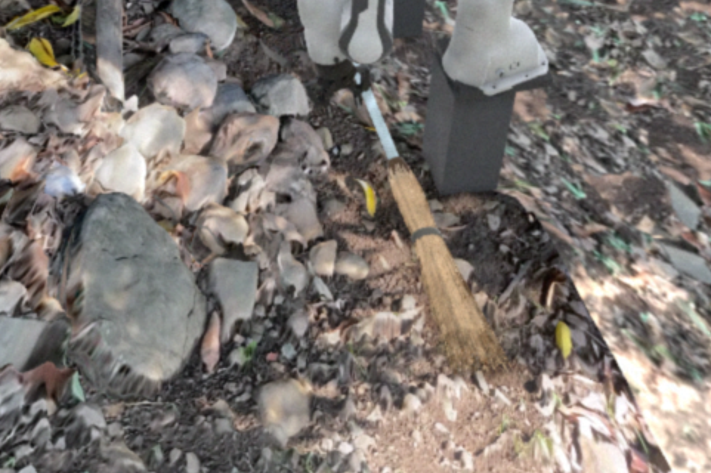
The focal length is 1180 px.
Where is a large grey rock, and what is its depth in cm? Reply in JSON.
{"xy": [135, 342], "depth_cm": 209.9}
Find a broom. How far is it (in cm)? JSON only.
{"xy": [456, 322], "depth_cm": 235.6}
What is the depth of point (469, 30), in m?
2.37
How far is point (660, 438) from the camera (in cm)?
238.3
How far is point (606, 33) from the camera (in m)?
3.38
